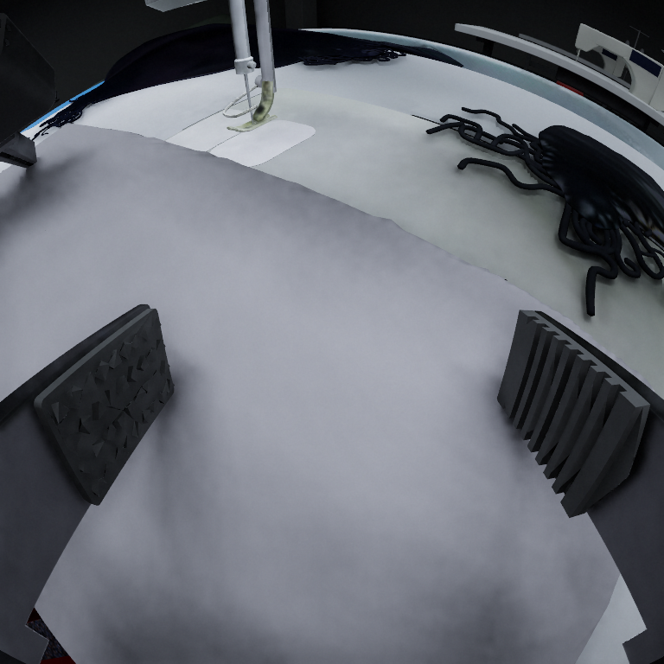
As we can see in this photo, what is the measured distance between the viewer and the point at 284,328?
8.5 centimetres

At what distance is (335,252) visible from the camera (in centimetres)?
10.0

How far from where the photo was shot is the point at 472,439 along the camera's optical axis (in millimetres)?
69

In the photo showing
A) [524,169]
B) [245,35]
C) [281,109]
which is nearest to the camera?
[245,35]

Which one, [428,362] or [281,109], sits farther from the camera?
[281,109]

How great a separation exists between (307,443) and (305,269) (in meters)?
0.05

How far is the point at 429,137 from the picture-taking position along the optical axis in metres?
0.15

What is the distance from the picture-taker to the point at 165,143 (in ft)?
0.49

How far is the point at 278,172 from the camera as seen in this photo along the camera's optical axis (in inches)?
5.21

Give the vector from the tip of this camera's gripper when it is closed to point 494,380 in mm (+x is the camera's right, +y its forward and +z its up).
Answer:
(40, 7, -7)

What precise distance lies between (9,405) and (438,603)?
84 millimetres

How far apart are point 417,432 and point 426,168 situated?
0.12m

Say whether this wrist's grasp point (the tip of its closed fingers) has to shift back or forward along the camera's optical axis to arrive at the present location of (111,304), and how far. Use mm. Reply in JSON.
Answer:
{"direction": "forward", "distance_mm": 19}

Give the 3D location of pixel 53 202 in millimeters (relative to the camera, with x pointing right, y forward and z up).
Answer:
(-159, 129, 74)

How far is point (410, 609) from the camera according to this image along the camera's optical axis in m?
0.05

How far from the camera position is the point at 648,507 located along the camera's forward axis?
0.085 ft

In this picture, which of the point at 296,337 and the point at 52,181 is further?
the point at 52,181

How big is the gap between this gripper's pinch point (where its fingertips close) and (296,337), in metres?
0.02

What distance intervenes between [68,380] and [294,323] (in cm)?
5.7

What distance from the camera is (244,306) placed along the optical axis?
8.9 cm

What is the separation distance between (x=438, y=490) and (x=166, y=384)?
2.64 inches

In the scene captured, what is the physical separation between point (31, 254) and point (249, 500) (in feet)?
0.49

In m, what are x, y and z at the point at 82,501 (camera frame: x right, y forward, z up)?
(-0.042, 0.039, -0.029)

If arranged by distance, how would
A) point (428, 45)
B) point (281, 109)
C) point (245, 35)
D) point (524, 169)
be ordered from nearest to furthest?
point (245, 35) → point (524, 169) → point (281, 109) → point (428, 45)

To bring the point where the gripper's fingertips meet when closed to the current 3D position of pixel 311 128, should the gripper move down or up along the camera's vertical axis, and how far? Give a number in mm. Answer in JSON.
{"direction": "up", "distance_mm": 119}

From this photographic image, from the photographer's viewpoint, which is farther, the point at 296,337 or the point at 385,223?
the point at 385,223

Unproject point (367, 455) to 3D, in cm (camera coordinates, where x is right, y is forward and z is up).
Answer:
(0.8, 6.8, -2.7)
